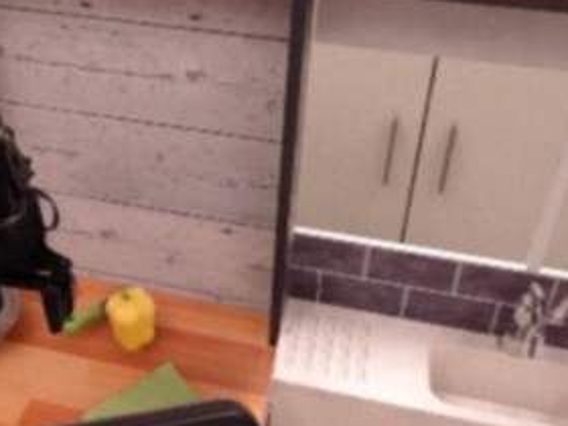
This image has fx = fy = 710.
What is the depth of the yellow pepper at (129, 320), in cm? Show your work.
Actual size ≈ 6.4 cm
Edge pixels: (129, 288), (129, 350)
Apparent size = 350 − 288 = 62 px
Depth = focal length × actual size ÷ apparent size = 710 × 6.4 ÷ 62 = 73.3 cm
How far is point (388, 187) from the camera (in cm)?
134.2
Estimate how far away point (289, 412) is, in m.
0.714
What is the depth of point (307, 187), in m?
1.386
